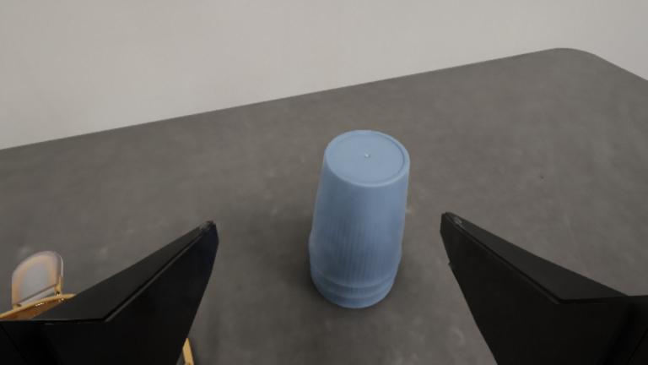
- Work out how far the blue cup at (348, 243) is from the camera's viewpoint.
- 22.9 cm.
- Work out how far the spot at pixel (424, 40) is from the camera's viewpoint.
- 56.3 cm.
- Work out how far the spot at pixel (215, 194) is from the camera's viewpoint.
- 38.7 cm.
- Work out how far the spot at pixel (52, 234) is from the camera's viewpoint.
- 34.8 cm.
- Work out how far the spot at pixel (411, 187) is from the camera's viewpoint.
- 39.5 cm.
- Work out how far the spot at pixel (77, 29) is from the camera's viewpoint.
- 38.6 cm.
